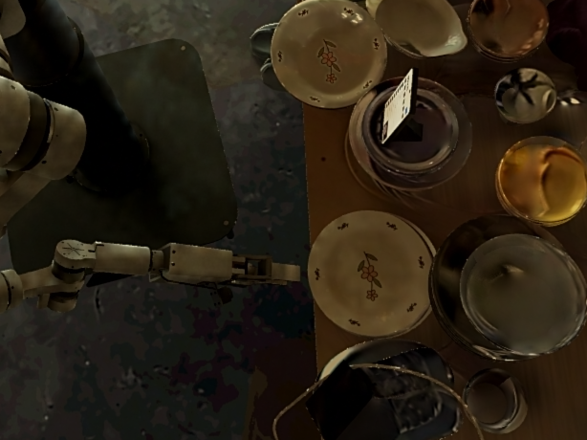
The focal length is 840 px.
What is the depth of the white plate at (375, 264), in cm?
129.7
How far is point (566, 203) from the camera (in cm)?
130.4
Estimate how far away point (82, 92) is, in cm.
152.1
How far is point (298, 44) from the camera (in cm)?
143.8
